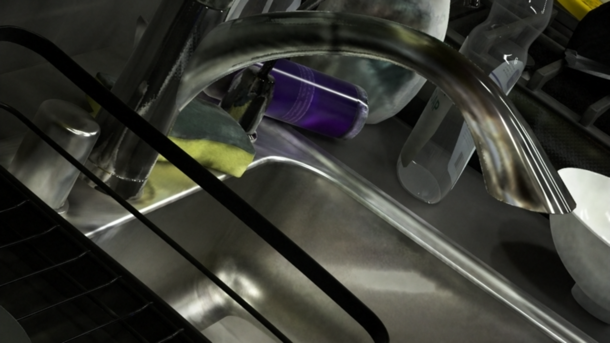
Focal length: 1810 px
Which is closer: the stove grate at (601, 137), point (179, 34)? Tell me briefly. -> The nearer to the camera, of the stove grate at (601, 137) and point (179, 34), is point (179, 34).
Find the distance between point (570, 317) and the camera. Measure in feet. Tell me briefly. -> The depth of point (570, 317) is 4.7 ft.
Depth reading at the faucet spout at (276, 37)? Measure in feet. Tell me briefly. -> The estimated depth of the faucet spout at (276, 37) from the camera is 3.8 ft.
